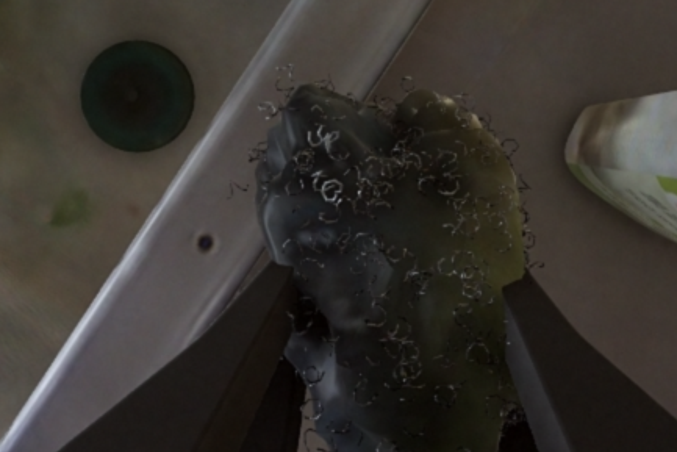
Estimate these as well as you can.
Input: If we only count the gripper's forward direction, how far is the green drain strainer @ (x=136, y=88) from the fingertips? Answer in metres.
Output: That'd be 0.251 m.
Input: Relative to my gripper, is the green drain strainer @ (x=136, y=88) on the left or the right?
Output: For the green drain strainer @ (x=136, y=88), it's left.
